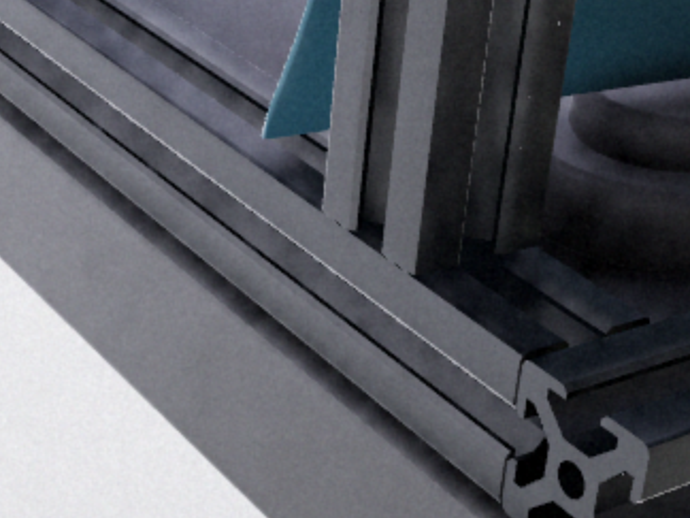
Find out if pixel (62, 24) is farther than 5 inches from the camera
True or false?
true

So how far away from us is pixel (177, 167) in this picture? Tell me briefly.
Pixel (177, 167) sits about 9.9 inches away.

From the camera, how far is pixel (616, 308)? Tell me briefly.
Close to 7.7 inches.

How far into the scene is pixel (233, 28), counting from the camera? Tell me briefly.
I'd estimate 13.0 inches.

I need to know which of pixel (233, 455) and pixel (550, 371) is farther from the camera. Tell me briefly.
Pixel (233, 455) is the more distant one.

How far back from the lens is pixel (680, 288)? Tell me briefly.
I'd estimate 9.8 inches.

